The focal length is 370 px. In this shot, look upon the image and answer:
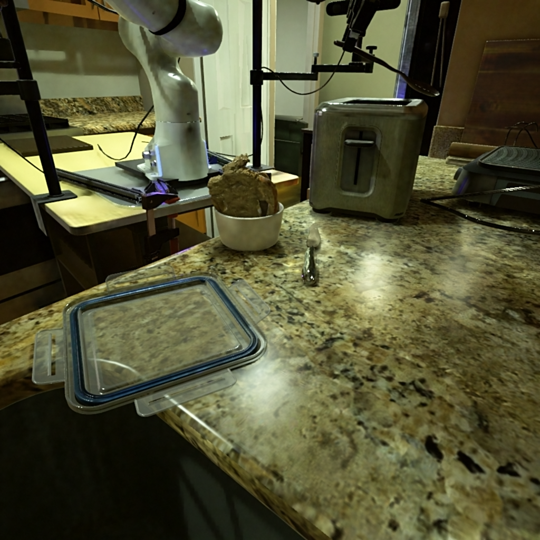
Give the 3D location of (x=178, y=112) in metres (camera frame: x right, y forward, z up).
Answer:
(-0.221, 0.894, 0.380)

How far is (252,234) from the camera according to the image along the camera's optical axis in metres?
0.536

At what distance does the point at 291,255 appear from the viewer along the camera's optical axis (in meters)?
0.551

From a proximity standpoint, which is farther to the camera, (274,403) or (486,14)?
(486,14)

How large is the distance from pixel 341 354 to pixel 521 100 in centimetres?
107.0

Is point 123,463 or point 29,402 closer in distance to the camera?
point 29,402

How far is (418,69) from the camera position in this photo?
1.205m

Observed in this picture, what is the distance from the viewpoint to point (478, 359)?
0.352 m

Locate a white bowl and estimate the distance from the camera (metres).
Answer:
[238,229], 0.532 metres

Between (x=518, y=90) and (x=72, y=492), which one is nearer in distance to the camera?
(x=72, y=492)

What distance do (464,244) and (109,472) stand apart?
59.2 centimetres

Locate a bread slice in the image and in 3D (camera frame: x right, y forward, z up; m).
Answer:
(242, 193), at (-0.039, 0.528, 0.109)

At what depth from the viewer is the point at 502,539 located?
21.5cm

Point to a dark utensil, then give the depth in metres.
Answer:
[423,90], 0.784 metres

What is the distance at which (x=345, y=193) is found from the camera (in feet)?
2.203

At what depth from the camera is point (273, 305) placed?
1.413 ft

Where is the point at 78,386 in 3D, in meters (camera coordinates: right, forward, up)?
(-0.158, 0.306, -0.096)

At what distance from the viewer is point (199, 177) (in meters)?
0.976

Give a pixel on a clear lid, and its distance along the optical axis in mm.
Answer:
(166,335), 374 mm

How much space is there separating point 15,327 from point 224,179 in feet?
1.010

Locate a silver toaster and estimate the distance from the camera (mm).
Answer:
(372,146), 622 mm

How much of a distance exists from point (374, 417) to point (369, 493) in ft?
0.205

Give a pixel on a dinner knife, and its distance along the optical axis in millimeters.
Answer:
(310, 269), 492 millimeters
